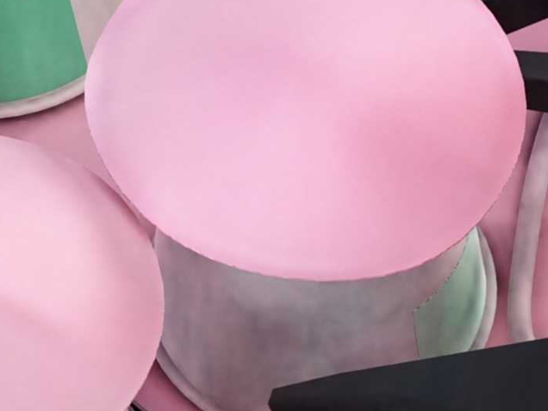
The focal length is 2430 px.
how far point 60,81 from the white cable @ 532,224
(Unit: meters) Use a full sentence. The distance from point 60,81 to the white cable @ 532,224 is 0.104 m.
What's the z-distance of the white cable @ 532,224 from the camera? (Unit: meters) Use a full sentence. Relative to the camera, the white cable @ 532,224 sits at a depth of 0.489 m.
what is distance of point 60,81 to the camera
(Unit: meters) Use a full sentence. From the viewpoint of this photo, point 60,81 is 0.510 m away.
